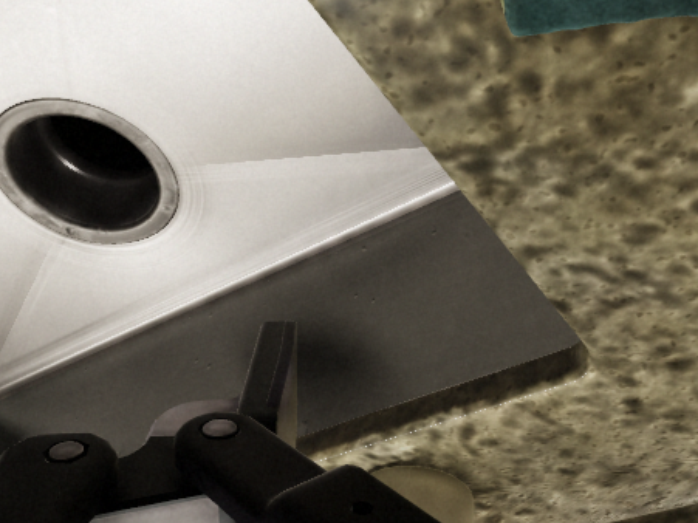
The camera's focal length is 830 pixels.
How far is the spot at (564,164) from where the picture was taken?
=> It's roughly 0.257 m from the lens.
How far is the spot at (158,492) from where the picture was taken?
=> It's roughly 0.107 m from the lens.
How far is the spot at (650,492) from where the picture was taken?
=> It's roughly 0.397 m from the lens.
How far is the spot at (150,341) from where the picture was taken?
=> It's roughly 0.580 m from the lens.
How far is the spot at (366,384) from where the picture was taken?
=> It's roughly 0.419 m from the lens.
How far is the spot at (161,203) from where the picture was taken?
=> It's roughly 0.517 m from the lens.
